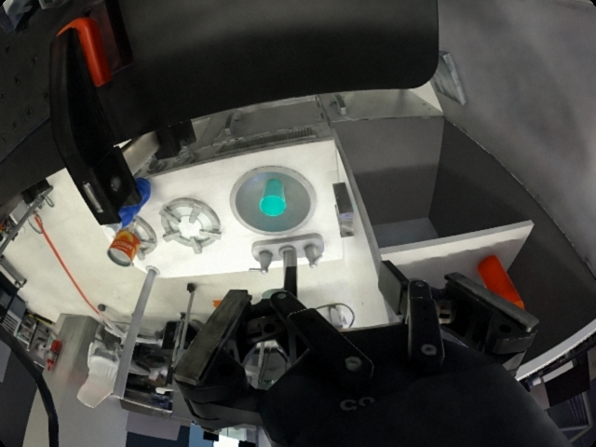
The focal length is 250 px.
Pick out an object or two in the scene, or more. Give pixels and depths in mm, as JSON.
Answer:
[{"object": "sink bowl", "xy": [243, 203], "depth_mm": 506}, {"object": "dark grey panel", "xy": [284, 121], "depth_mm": 506}, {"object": "teal cup", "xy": [274, 199], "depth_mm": 519}, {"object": "faucet handle", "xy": [312, 250], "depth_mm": 522}, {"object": "orange tin can", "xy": [133, 244], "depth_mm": 476}]

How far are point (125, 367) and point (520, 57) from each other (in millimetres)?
778

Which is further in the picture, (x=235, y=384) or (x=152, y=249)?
(x=152, y=249)

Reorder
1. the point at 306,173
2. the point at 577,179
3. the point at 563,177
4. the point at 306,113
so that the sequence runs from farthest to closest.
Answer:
the point at 306,113 → the point at 306,173 → the point at 563,177 → the point at 577,179

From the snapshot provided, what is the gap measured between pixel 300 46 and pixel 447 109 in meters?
0.434

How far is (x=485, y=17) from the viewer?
0.130 m

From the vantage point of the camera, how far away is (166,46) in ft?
0.298

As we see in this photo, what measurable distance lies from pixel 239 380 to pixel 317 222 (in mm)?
453

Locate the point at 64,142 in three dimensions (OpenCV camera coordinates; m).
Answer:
(-0.101, -0.035, 0.073)

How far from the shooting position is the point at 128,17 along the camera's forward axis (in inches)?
2.98

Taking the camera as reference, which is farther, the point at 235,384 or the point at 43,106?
the point at 43,106

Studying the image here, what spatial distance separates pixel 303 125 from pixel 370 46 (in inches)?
15.40

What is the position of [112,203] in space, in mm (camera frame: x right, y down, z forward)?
(-91, -10, 101)

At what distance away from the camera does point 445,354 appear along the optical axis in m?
0.071

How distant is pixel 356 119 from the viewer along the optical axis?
0.454 meters

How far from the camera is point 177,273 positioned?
62.1cm

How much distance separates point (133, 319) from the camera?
48.4cm

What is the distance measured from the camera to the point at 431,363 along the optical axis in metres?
0.062
